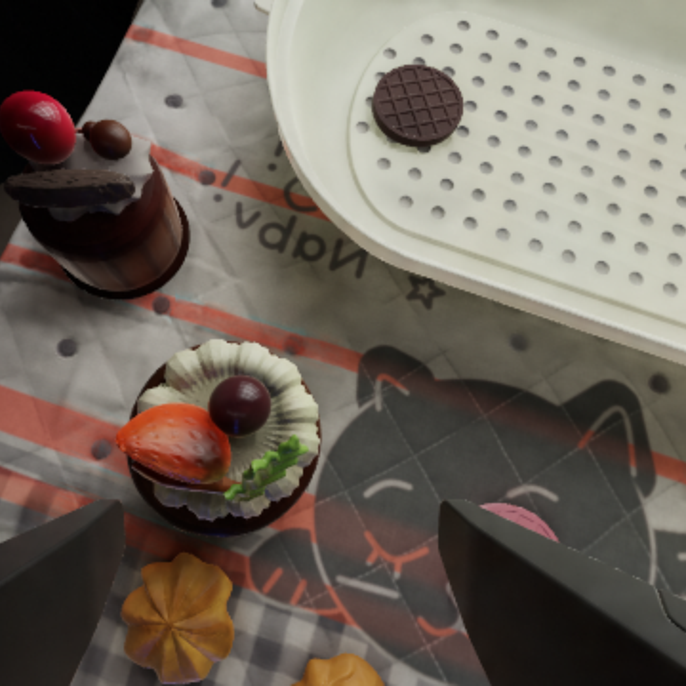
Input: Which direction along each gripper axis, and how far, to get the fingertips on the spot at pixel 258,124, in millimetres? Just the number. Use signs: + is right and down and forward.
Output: (-13, -123, 163)
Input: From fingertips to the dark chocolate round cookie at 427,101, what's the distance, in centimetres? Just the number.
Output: 21.7
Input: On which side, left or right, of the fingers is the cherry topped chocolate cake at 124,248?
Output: left
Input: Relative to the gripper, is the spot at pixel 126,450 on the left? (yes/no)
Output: yes
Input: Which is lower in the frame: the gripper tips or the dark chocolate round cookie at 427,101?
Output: the gripper tips
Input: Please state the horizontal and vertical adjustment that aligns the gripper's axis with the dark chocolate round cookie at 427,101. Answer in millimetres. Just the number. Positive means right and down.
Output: (71, -132)
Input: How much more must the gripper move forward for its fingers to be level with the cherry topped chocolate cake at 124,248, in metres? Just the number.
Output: 0.093
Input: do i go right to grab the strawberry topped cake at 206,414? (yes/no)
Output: no
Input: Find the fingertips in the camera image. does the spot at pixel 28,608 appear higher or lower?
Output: lower
